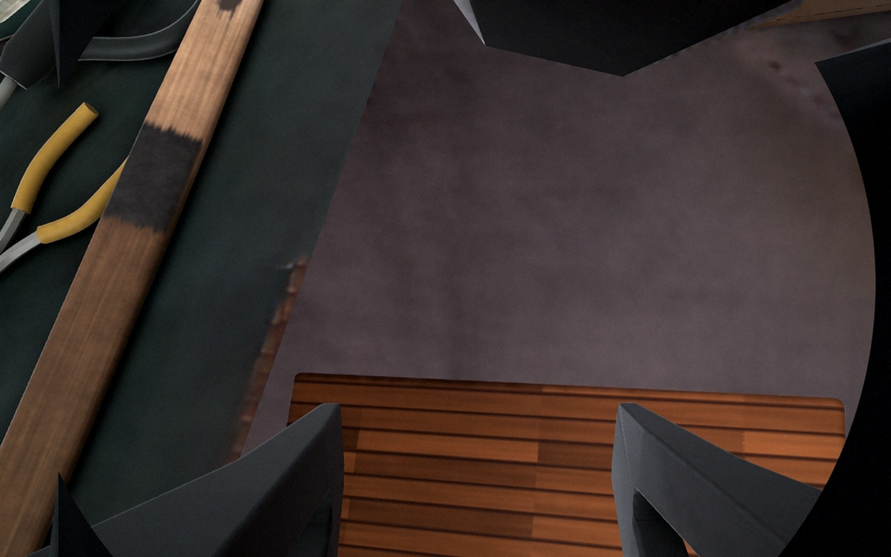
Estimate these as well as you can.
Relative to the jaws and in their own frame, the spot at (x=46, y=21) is 174 mm to the left, 27 mm up and 262 mm forward.
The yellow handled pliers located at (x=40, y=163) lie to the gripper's left.
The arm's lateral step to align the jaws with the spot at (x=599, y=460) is 96 mm to the right.
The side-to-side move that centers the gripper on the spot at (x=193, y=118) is 106 mm to the left.
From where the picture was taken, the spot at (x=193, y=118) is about 341 mm away.
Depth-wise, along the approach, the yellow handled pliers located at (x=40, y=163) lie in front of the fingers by 236 mm.
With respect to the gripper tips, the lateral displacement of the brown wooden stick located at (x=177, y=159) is 111 mm to the left.
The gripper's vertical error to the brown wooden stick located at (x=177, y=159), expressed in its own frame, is 19 mm down.
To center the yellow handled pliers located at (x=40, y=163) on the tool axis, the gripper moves 176 mm to the left and 27 mm down.
